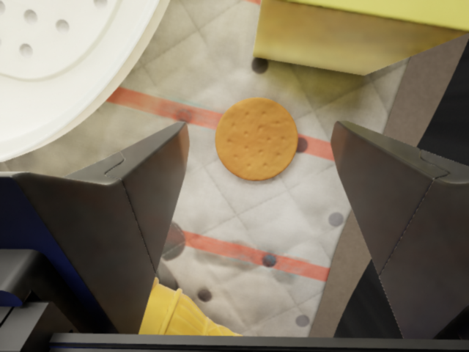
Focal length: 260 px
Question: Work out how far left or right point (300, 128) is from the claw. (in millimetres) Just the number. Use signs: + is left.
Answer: -24

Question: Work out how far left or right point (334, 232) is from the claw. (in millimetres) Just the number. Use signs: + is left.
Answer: -47

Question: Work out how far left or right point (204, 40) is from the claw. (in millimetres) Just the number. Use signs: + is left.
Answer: +27

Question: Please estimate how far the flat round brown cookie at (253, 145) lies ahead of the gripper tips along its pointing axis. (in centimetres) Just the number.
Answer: 2.2

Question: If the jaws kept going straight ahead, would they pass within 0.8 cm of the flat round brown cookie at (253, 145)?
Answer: no

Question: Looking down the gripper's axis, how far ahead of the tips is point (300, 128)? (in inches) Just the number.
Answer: 1.2

